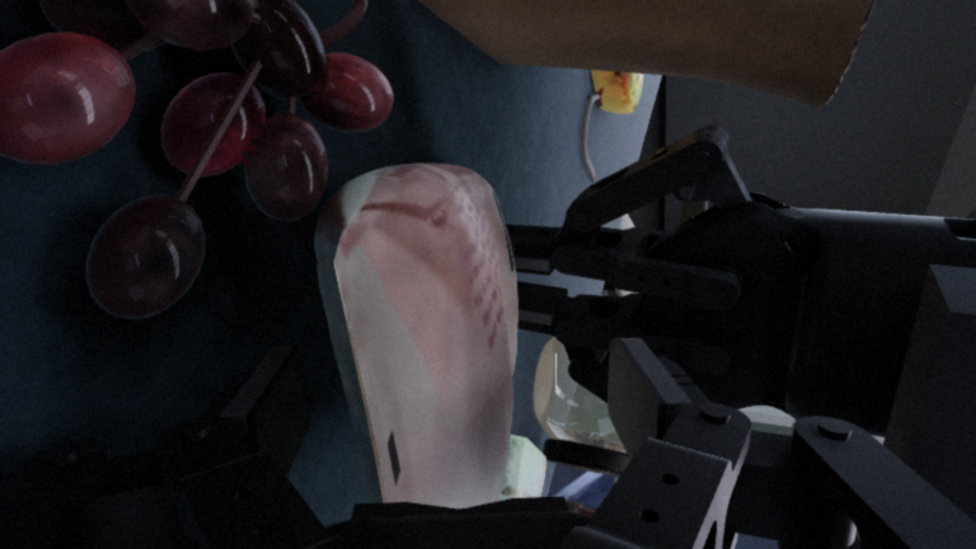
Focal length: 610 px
[INFO] the yellow tape measure approach depth from the fingertips: 367 millimetres
[INFO] alignment offset from the gripper axis to the yellow tape measure: right: 137 millimetres; up: 78 millimetres
[INFO] planar fingertip move to the surface at [713, 178]: right: 87 millimetres; up: 42 millimetres
[INFO] TCP lateral offset to the surface at [603, 37]: right: 55 millimetres
[INFO] the surface at [355, 501] side-to-side offset from the jaws: left: 38 millimetres
[INFO] fingers to the surface at [603, 37] forward along the gripper's pointing direction: 99 millimetres
